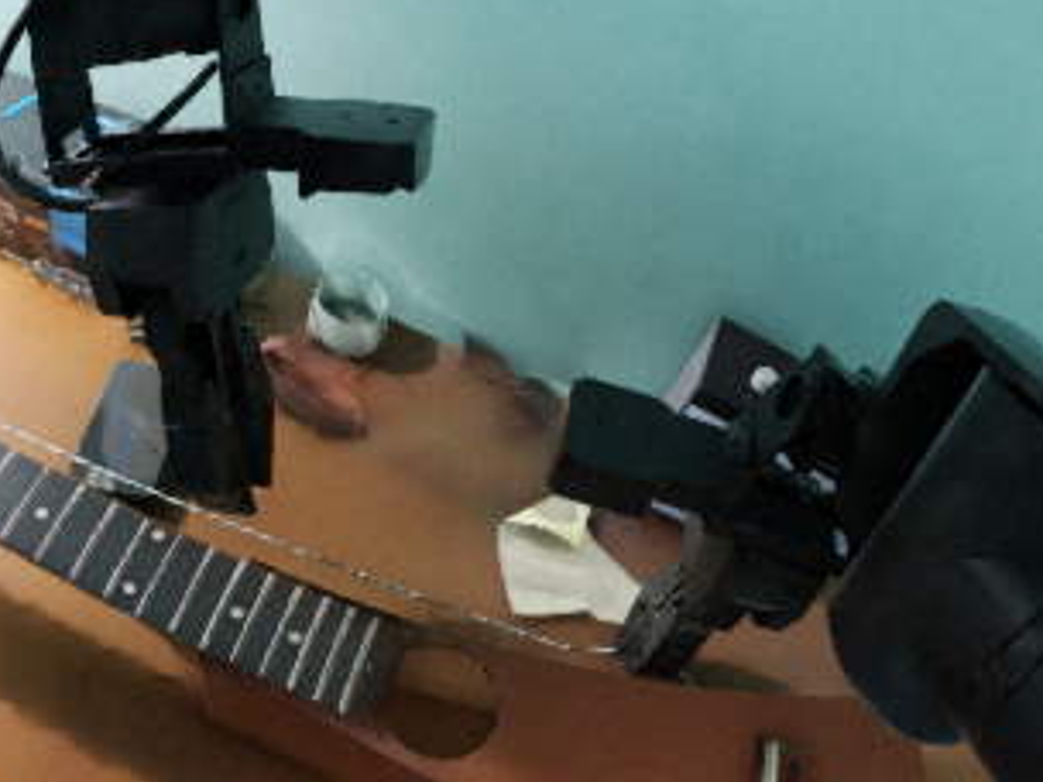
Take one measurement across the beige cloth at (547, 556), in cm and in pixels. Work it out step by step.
Real size ≈ 8.5 cm
Edge pixels: (498, 551), (616, 563)
Size in the image = √((616 - 498)² + (563 - 551)²) = 119 px
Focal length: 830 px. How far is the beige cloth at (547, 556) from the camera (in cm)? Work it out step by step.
Depth = focal length × real size / size in the image = 830 × 8.5 / 119 = 59.3 cm
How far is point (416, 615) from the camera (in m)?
0.507
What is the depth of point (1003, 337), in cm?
23.8
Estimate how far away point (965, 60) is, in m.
0.385
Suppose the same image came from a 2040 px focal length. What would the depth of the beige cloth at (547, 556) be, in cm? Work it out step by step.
Depth = focal length × real size / size in the image = 2040 × 8.5 / 119 = 145.7 cm
